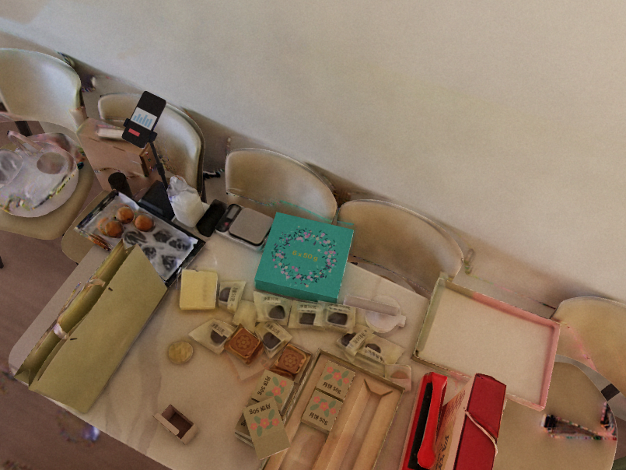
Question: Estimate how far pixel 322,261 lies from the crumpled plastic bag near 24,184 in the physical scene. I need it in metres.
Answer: 1.20

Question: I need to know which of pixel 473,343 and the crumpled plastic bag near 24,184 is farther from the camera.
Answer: crumpled plastic bag near 24,184

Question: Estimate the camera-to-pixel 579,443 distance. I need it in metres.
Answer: 1.88

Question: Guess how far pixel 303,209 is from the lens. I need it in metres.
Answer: 2.02

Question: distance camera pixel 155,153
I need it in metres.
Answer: 1.78

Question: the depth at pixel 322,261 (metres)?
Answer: 1.78

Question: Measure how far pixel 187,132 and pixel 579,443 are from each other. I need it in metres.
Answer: 1.75

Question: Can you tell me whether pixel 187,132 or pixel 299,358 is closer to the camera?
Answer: pixel 299,358

